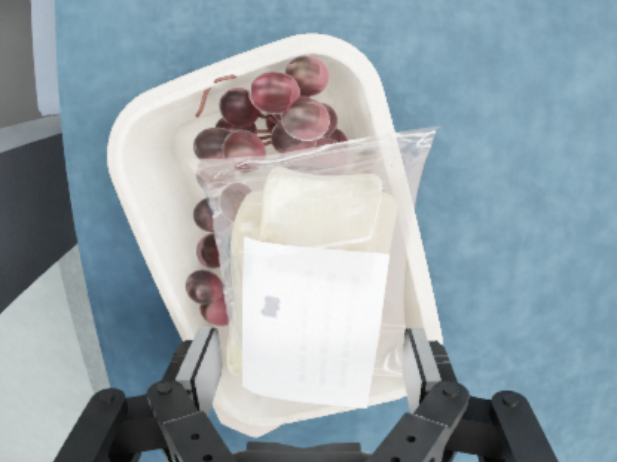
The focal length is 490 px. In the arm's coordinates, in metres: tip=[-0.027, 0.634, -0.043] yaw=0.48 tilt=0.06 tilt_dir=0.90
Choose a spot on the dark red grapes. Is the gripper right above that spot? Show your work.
Dark red grapes: at (280, 91)
Where the gripper would land: (311, 340)
Offset right in the image: about -0.009 m
Offset up in the image: about 0.096 m
Image right, in the arm's axes = (cos(yaw), sin(yaw)) = (cos(0.48), sin(0.48)) = (0.887, 0.462)
Image up, in the arm's axes = (-sin(yaw), cos(yaw)) = (-0.462, 0.887)
Move = offset right * image right + offset up * image up = -0.009 * (0.887, 0.462) + 0.096 * (-0.462, 0.887) = (-0.052, 0.081) m
New position = tip + move = (-0.027, 0.634) + (-0.052, 0.081) = (-0.079, 0.715) m
Distance to move = sqrt((-0.052)^2 + 0.081^2) = 0.096 m
Lined up (within 0.02 m)? 0.096 >= 0.02, so no
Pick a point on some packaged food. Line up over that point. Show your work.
Packaged food: at (298, 214)
Where the gripper would land: (311, 340)
Offset right in the image: about -0.003 m
Offset up in the image: about 0.052 m
Image right, in the arm's axes = (cos(yaw), sin(yaw)) = (cos(0.48), sin(0.48)) = (0.887, 0.462)
Image up, in the arm's axes = (-sin(yaw), cos(yaw)) = (-0.462, 0.887)
Move = offset right * image right + offset up * image up = -0.003 * (0.887, 0.462) + 0.052 * (-0.462, 0.887) = (-0.027, 0.045) m
New position = tip + move = (-0.027, 0.634) + (-0.027, 0.045) = (-0.054, 0.679) m
Distance to move = sqrt((-0.027)^2 + 0.045^2) = 0.052 m
Lined up before moving (within 0.02 m)? 0.052 >= 0.02, so no
